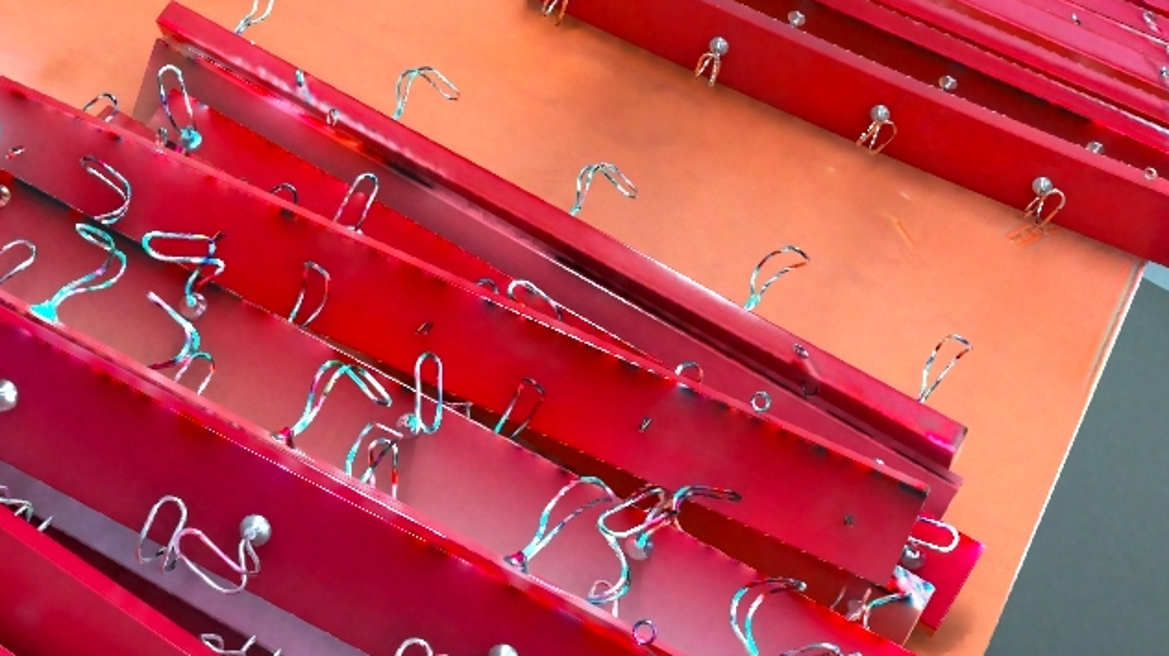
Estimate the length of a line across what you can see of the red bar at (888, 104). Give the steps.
Actual size ≈ 4.6 cm
Edges: (869, 151), (902, 74)
Size in the image = √((902 - 869)² + (151 - 74)²) = 84 px
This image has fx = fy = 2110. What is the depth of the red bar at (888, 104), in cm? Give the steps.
Depth = focal length × actual size / size in the image = 2110 × 4.6 / 84 = 115.5 cm
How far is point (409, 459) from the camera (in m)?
0.757
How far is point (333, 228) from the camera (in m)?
0.817
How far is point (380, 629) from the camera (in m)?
0.659
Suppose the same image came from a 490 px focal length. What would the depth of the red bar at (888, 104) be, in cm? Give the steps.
Depth = focal length × actual size / size in the image = 490 × 4.6 / 84 = 26.8 cm
